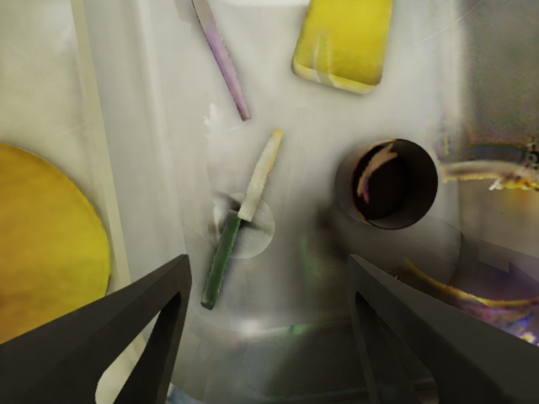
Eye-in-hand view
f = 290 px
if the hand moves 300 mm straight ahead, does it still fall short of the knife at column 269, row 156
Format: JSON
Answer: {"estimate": false}
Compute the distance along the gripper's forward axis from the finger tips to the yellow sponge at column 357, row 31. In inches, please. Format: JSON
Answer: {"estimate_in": 7.8}
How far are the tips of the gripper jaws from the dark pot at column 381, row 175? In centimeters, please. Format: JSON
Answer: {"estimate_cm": 20.7}
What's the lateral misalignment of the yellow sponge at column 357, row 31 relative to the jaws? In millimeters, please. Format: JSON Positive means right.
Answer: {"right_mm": 76}
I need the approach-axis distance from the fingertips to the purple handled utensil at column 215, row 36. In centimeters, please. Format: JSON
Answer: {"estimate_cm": 20.6}
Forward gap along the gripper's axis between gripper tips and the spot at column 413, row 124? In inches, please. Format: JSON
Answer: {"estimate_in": 7.7}
